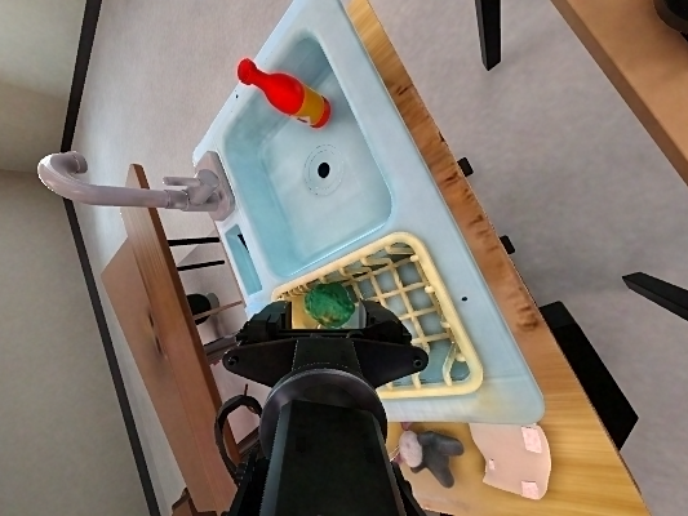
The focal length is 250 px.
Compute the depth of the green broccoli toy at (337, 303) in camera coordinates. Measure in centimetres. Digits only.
25.3

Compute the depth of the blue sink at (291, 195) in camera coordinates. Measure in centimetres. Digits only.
33.0

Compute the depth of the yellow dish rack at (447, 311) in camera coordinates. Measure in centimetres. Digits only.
19.2

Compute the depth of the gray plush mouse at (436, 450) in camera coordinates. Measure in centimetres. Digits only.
28.5

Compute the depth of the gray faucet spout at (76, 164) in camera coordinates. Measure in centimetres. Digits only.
22.7

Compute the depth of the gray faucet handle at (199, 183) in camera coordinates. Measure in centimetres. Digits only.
25.5

